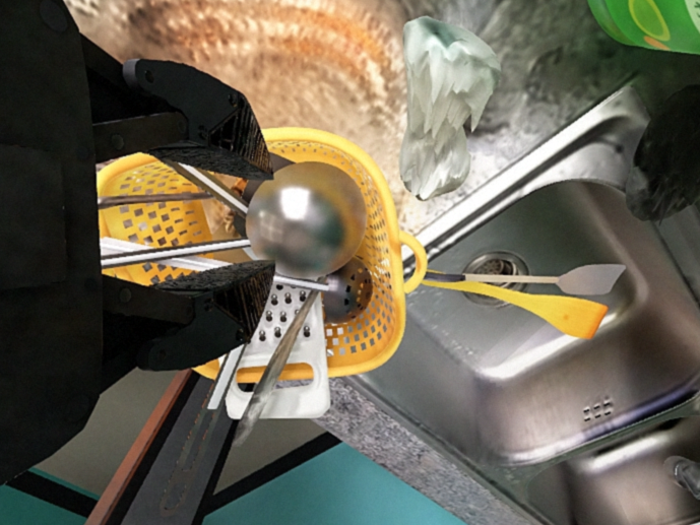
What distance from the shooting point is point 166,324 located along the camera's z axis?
0.123 metres

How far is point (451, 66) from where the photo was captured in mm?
263

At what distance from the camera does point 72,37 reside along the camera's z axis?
0.072 m

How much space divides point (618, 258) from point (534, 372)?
0.239 metres

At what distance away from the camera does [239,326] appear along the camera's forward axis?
0.510 ft

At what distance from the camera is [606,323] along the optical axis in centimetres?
59.5

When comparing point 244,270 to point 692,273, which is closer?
point 244,270

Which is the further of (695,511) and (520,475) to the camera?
(695,511)

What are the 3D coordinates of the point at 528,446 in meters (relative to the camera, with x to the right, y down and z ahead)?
(0.281, 0.283, 0.580)

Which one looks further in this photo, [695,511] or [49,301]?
[695,511]

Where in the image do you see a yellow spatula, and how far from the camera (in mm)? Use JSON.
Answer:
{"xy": [574, 321], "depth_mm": 593}

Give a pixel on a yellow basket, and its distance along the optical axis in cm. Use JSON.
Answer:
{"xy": [382, 348], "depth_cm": 35.8}

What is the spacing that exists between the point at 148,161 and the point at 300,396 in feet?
0.776

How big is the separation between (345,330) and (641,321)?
1.570 feet

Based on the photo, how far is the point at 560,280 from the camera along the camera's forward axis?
556mm

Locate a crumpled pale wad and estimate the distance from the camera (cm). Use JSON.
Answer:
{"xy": [430, 157], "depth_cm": 30.4}

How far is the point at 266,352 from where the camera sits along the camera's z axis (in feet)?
1.232

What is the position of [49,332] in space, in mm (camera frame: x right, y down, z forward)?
(-49, 11, 70)

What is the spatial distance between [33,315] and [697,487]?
0.485 metres

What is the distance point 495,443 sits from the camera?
59.8 centimetres
